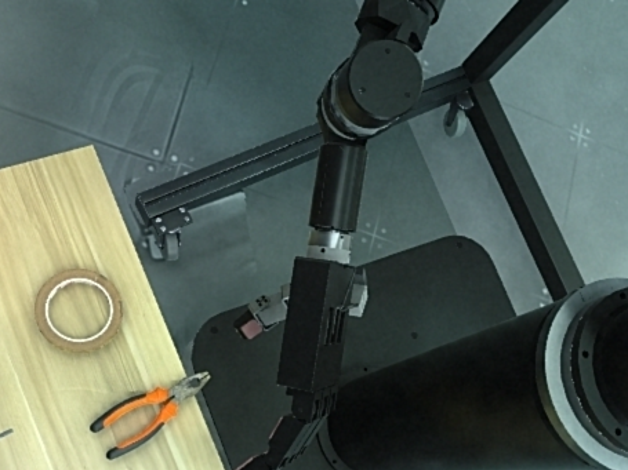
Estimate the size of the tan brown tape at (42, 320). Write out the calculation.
Real span ≈ 10.7 cm
Opposite edges: (34, 310), (122, 310)
Span in the image = 122 - 34 = 88 px
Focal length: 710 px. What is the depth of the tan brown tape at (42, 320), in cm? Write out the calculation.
Depth = focal length × real span / span in the image = 710 × 10.7 / 88 = 86.3 cm
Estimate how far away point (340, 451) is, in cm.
112.8
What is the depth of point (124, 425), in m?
0.885
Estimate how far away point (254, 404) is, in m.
1.148
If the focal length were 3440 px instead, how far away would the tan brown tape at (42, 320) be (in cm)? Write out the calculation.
Depth = focal length × real span / span in the image = 3440 × 10.7 / 88 = 418.3 cm
